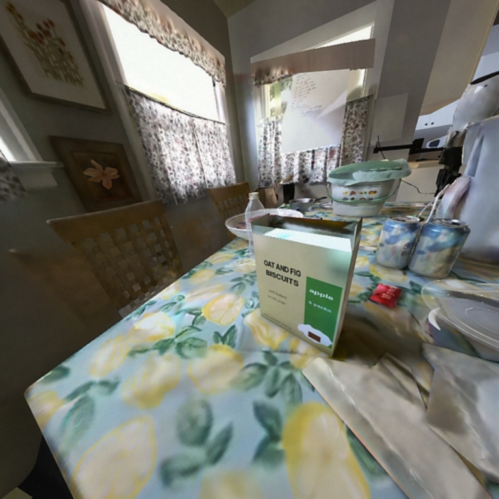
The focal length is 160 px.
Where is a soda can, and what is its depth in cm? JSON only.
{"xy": [451, 236], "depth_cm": 30.8}
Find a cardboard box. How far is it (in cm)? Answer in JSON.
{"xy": [318, 264], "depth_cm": 18.7}
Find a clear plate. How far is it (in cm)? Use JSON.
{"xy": [455, 306], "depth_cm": 28.3}
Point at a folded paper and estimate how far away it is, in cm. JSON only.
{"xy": [370, 403], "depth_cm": 18.3}
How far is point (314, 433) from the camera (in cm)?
16.9
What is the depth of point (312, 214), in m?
0.926
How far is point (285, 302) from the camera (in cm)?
25.0
